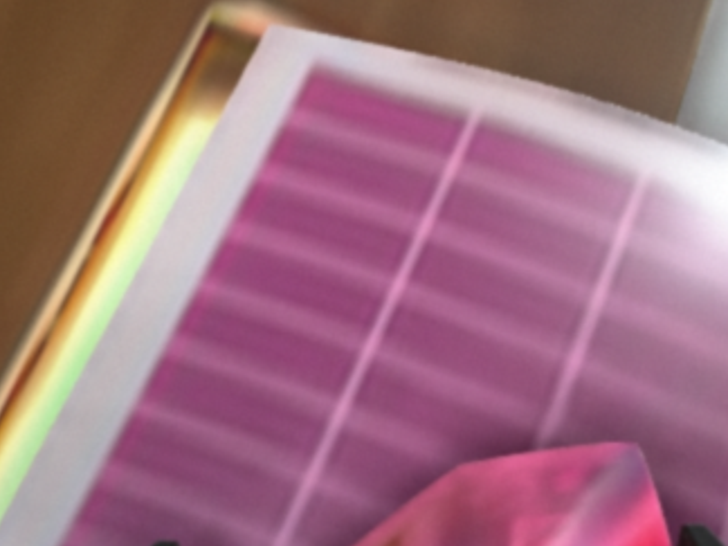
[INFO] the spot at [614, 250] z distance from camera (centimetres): 15.6
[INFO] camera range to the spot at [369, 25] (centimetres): 17.6
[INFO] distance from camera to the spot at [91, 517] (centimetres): 14.8
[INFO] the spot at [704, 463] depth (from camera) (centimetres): 14.4
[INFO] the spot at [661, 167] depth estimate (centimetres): 16.1
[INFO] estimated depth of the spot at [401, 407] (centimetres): 15.0
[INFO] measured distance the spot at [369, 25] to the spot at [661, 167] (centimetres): 6.0
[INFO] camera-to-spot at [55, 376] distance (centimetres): 15.8
